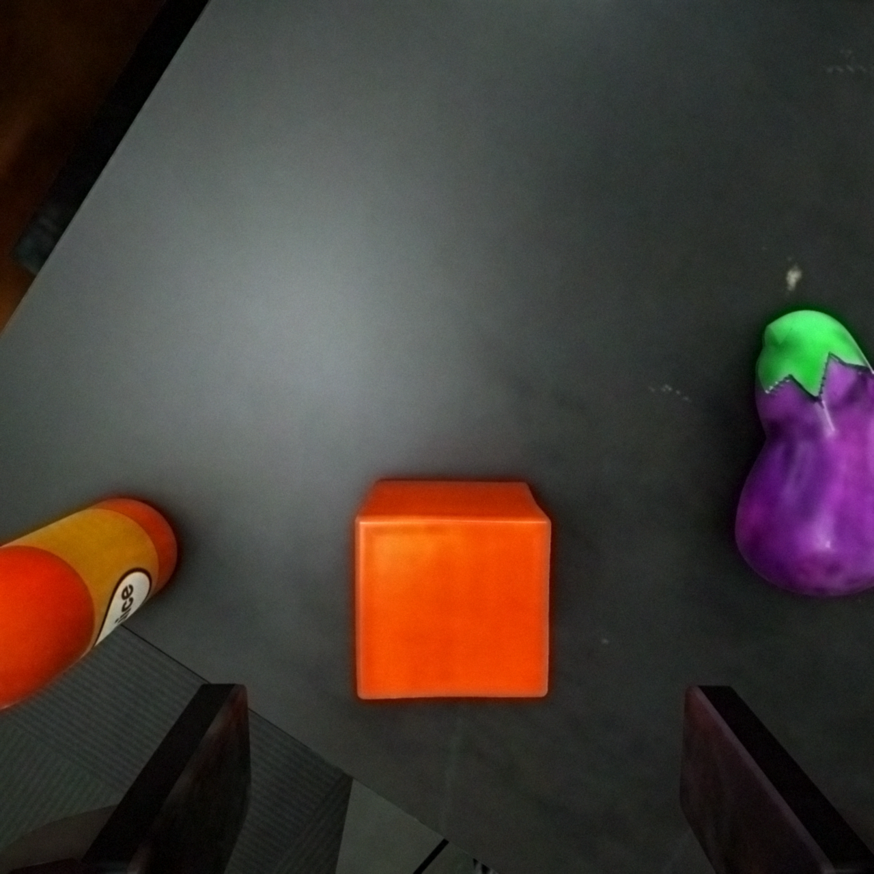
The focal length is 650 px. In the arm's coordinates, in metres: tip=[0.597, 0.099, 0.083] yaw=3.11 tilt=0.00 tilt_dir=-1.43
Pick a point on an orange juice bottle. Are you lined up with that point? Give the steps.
Orange juice bottle: pixel (49, 627)
Going straight down, the gripper lands at: (455, 611)
Gap right in the picture ≈ -0.085 m
Gap up in the picture ≈ 0.005 m (as if seen from straight overhead; perspective puts the point's pixel below the landing spot)
Picture right, in the arm's axes = (cos(yaw), sin(yaw)) = (cos(3.11), sin(3.11)) = (-1.000, 0.032)
Picture up, in the arm's axes = (-sin(yaw), cos(yaw)) = (-0.032, -1.000)
Move = gap right × picture right + gap up × picture up = -0.085 × (-1.000, 0.032) + 0.005 × (-0.032, -1.000) = (0.085, -0.008) m
Goal = tip + move = (0.597, 0.099) + (0.085, -0.008) = (0.682, 0.091) m
Distance to move = √(0.085² + (-0.008)²) = 0.085 m
Lined up (within 0.02 m)? 0.085 ≥ 0.02, so no
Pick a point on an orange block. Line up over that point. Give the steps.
Orange block: pixel (475, 546)
Going straight down, the gripper lands at: (455, 611)
Gap right in the picture ≈ 0.005 m
Gap up in the picture ≈ 0.016 m
Picture right, in the arm's axes = (cos(yaw), sin(yaw)) = (cos(3.11), sin(3.11)) = (-1.000, 0.032)
Picture up, in the arm's axes = (-sin(yaw), cos(yaw)) = (-0.032, -1.000)
Move = gap right × picture right + gap up × picture up = 0.005 × (-1.000, 0.032) + 0.016 × (-0.032, -1.000) = (-0.006, -0.016) m
Goal = tip + move = (0.597, 0.099) + (-0.006, -0.016) = (0.591, 0.083) m
Distance to move = √((-0.006)² + (-0.016)²) = 0.017 m
Lined up before moving (within 0.02 m)? 0.017 < 0.02, so yes
